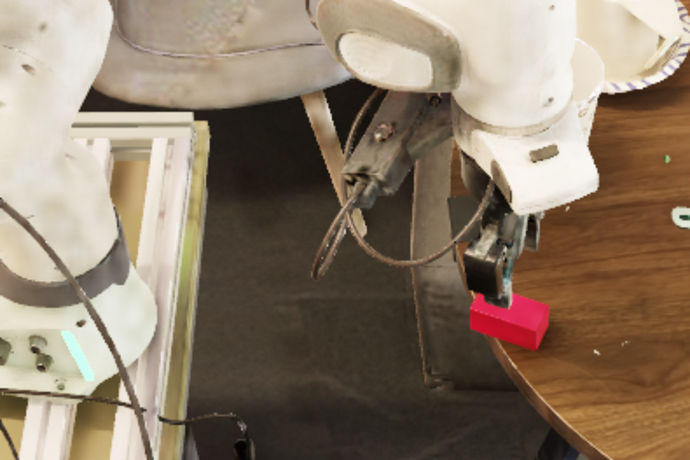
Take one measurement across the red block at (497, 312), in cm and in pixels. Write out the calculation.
Real size ≈ 6.5 cm
Edge pixels: (471, 304), (546, 329)
Size in the image = √((546 - 471)² + (329 - 304)²) = 79 px
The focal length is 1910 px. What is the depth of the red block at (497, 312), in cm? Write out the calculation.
Depth = focal length · real size / size in the image = 1910 · 6.5 / 79 = 157.2 cm
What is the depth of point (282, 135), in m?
3.106
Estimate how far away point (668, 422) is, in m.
1.532
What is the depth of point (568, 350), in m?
1.578
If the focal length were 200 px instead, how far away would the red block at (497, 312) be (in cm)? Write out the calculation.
Depth = focal length · real size / size in the image = 200 · 6.5 / 79 = 16.5 cm
